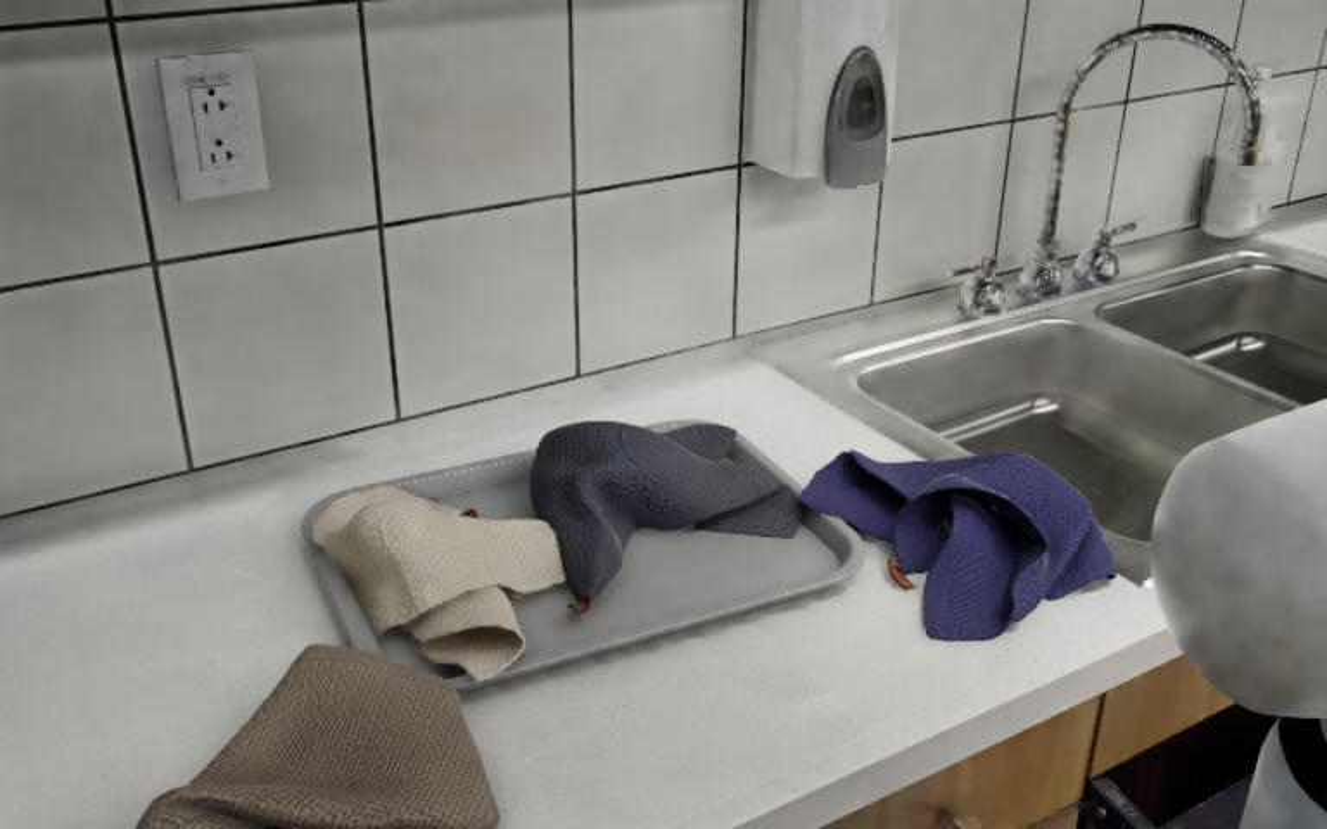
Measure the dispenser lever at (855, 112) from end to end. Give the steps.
Physical size ≈ 14.0 cm
Opposite edges: (855, 48), (855, 188)
Size in the image = 188 - 48 = 140 px
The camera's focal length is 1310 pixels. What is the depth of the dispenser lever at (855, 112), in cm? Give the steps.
Distance = focal length · physical size / size in the image = 1310 · 14.0 / 140 = 131.0 cm
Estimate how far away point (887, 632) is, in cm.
99.1
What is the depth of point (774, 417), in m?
1.317
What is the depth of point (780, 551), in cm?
108.7
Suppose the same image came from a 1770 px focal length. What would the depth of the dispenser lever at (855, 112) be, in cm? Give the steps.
Distance = focal length · physical size / size in the image = 1770 · 14.0 / 140 = 177.0 cm
